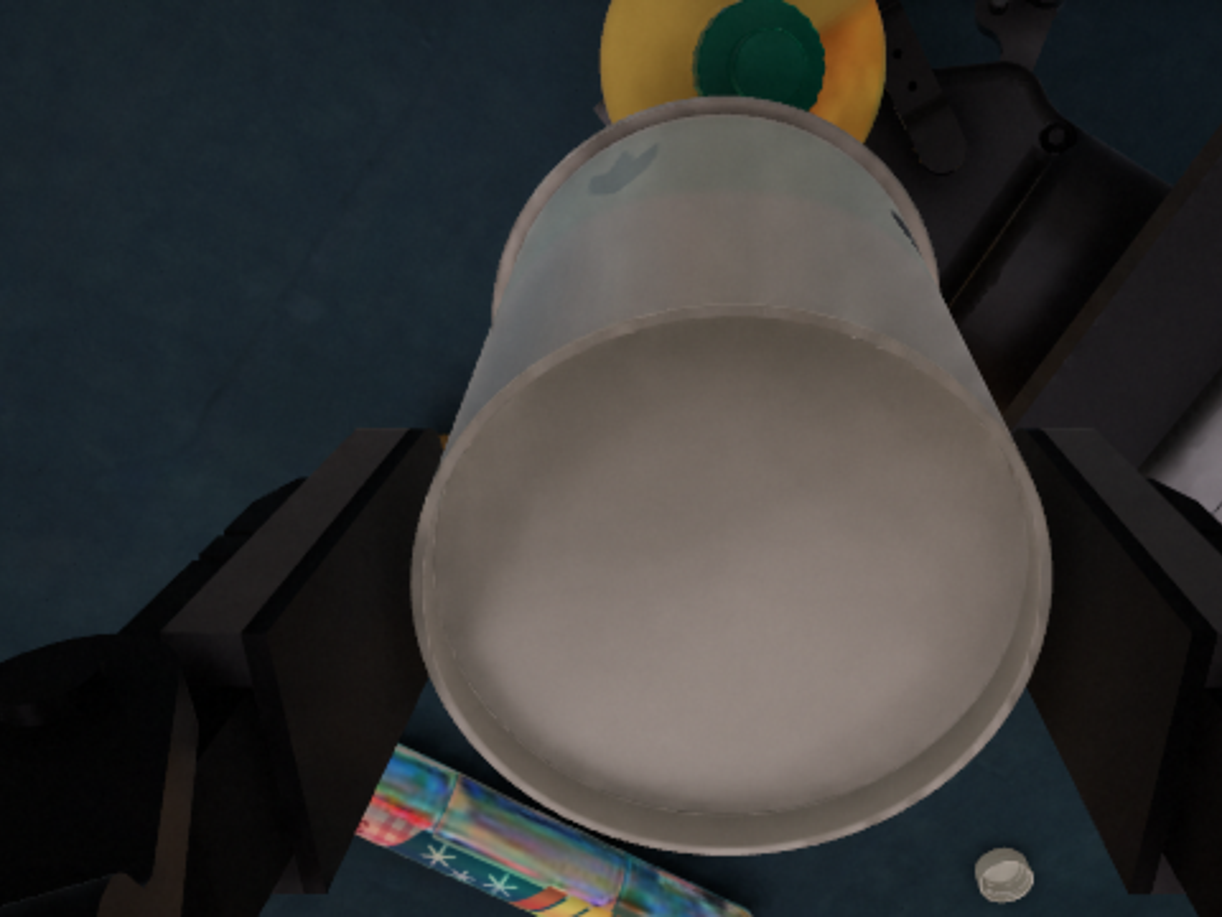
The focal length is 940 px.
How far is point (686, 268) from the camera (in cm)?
7.5
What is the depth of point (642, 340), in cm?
7.2
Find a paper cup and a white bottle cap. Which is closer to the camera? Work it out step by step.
Paper cup: at (731, 523), depth ≈ 7.8 cm
White bottle cap: at (1004, 882), depth ≈ 52.9 cm
Depths: 7.8 < 52.9
Closer to the camera: paper cup
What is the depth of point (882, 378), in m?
0.074
